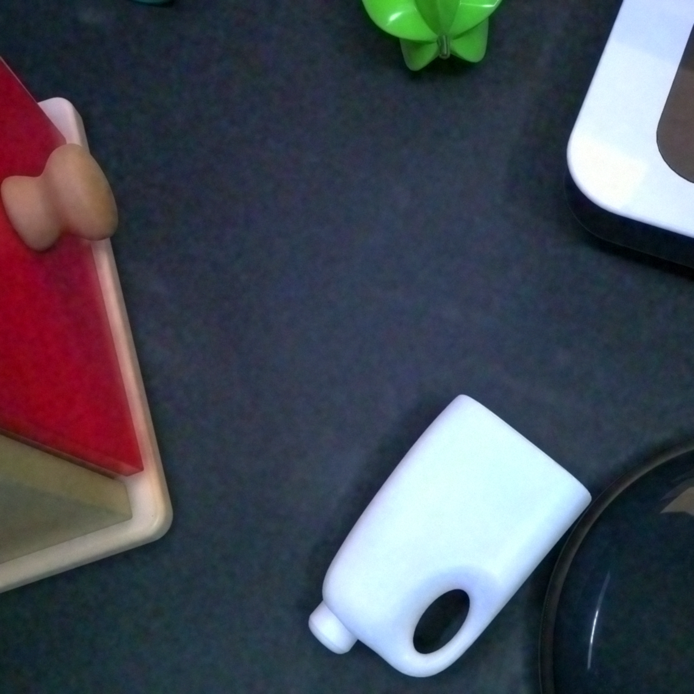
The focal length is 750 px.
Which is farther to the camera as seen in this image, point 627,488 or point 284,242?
point 284,242

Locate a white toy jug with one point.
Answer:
(450, 511)

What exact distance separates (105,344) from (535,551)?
12.5cm

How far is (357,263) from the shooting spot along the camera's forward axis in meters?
0.227

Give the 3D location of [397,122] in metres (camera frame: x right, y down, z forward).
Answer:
(0.016, -0.073, 0.242)

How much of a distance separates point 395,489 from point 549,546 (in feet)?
0.124

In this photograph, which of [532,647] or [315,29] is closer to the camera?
[532,647]

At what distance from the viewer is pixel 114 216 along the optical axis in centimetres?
18.1

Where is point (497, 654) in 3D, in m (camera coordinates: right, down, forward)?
(0.038, 0.077, 0.188)

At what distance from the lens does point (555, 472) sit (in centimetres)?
17.3

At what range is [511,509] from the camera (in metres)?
0.171

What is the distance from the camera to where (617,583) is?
0.176 metres

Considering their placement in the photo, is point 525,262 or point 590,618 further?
point 525,262

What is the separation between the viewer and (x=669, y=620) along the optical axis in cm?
17.0

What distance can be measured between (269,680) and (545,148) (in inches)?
6.84

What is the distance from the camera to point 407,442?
8.17 inches

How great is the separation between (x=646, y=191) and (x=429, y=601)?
4.51 inches

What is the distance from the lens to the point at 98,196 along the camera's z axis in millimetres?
173
